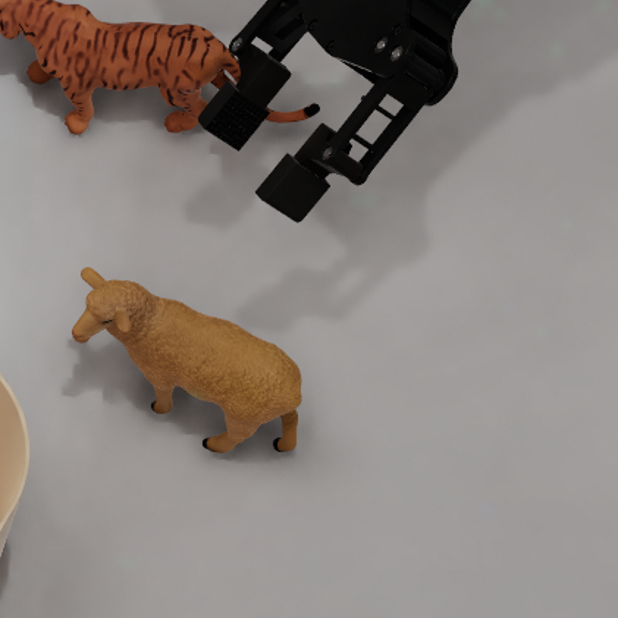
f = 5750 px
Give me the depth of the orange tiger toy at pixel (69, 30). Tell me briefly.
Depth: 6.8 feet.
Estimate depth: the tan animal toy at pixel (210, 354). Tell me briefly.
About 6.6 feet.
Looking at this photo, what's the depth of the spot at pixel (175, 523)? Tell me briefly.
Around 6.7 feet.
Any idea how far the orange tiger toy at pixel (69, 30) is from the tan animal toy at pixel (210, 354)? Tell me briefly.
About 0.5 feet apart.
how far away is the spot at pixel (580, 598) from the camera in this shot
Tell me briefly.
6.7 feet, roughly.
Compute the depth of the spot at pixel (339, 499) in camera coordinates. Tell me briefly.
About 6.7 feet.
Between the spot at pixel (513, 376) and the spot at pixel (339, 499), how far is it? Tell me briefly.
Roughly 0.3 feet.
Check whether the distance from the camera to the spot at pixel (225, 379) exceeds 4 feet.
yes
